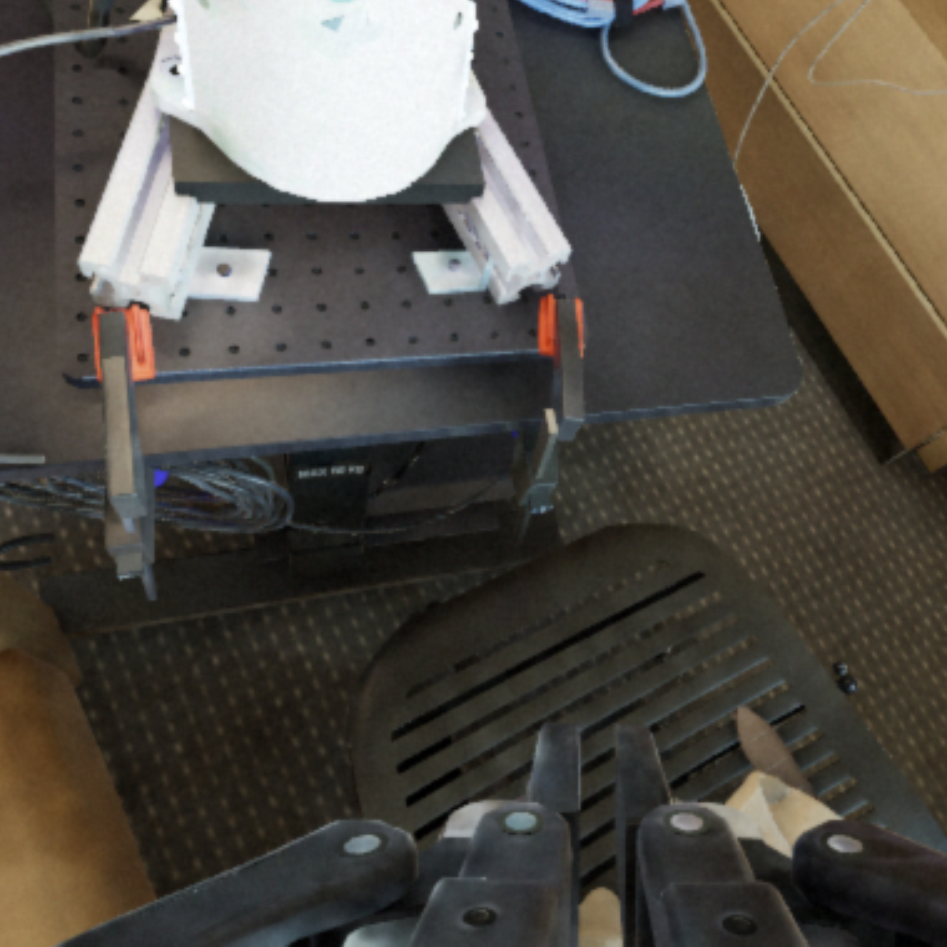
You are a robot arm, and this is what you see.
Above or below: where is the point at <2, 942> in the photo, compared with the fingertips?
below
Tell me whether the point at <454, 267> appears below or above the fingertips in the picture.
above
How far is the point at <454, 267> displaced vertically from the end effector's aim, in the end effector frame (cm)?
16.1 up
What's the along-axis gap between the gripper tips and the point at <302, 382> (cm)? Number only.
36.1
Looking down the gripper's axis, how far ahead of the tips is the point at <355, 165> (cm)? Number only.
32.3
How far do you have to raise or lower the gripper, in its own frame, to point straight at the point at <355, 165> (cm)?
20.3 up
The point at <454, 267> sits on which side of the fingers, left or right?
left
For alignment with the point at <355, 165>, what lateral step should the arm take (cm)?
12.5 left
